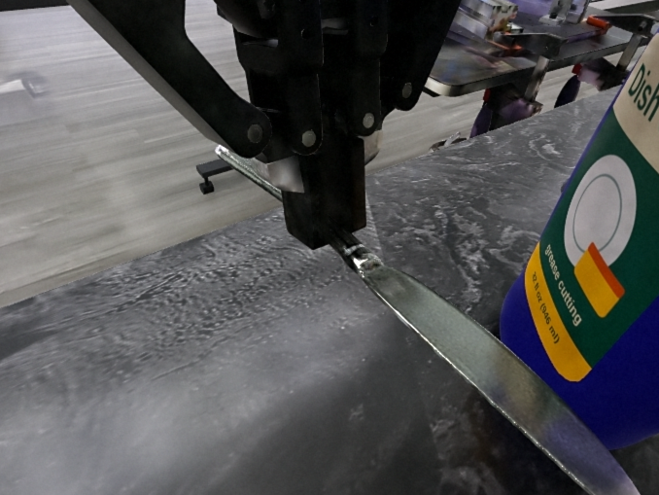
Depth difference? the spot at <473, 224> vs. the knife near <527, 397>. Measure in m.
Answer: about 0.177m
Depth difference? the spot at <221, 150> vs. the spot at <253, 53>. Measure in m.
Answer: about 0.083m
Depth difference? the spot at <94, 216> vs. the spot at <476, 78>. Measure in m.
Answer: about 1.009m
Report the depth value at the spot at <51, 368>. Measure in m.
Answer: about 0.195m
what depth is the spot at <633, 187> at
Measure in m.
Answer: about 0.136m
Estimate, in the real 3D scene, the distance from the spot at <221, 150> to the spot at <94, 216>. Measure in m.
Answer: about 1.592m
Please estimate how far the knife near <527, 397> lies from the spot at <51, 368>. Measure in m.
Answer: about 0.200m
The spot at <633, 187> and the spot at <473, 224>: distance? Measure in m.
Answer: about 0.160m
